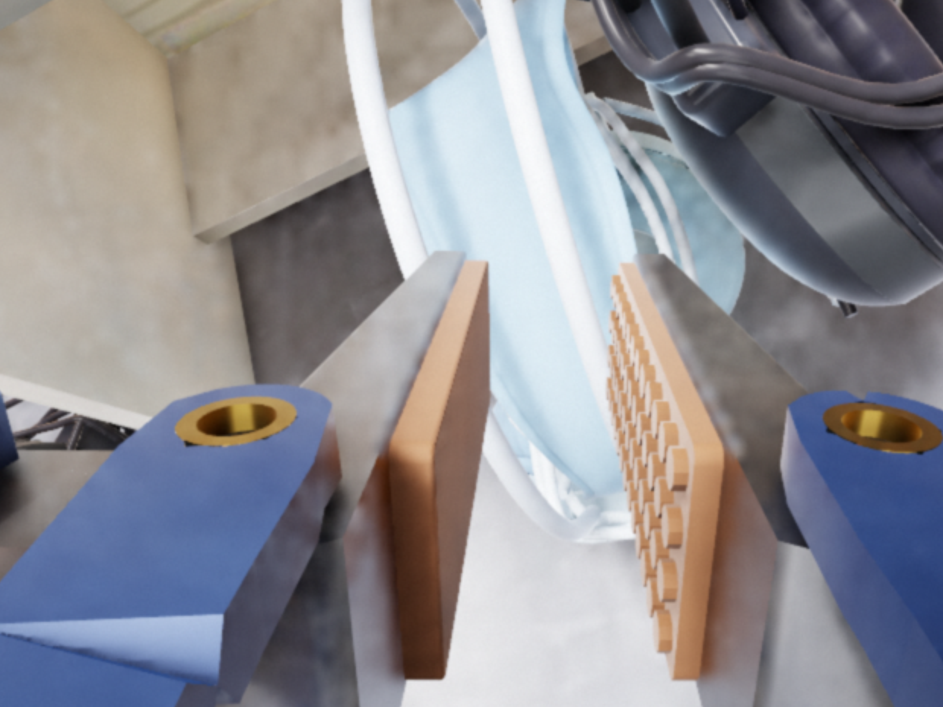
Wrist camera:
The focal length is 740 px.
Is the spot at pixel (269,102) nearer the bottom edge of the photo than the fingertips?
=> No.
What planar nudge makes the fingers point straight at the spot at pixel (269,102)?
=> Go 15.5 cm to the left and 1.8 cm up.
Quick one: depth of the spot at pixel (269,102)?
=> Looks like 41.9 cm.
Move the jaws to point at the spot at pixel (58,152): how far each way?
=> The offset is 21.6 cm to the left and 0.0 cm up.
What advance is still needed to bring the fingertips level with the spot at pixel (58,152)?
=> Approximately 24.9 cm.
